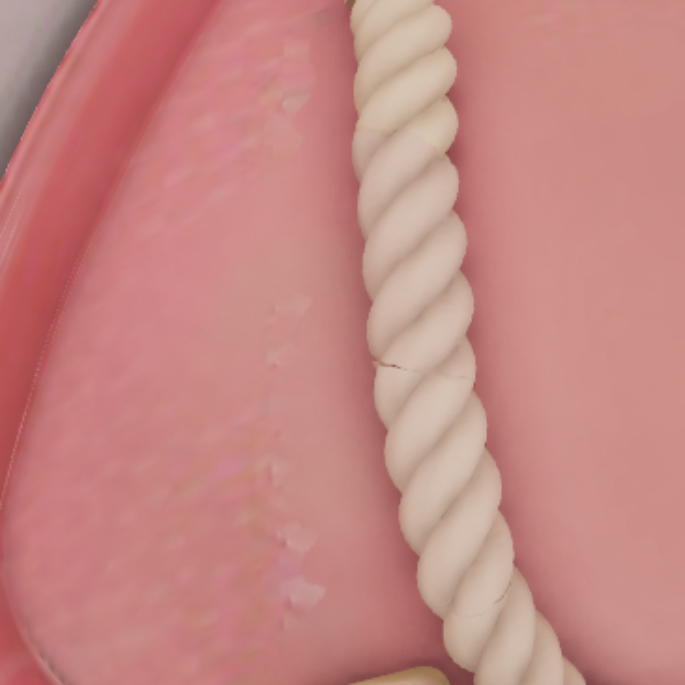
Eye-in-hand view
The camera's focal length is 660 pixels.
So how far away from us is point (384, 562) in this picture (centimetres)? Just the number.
12

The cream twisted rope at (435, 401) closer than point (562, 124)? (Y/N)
Y

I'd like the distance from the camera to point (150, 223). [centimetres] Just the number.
13

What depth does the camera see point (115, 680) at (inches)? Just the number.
5

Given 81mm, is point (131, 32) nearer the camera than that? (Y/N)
N

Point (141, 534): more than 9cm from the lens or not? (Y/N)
Y

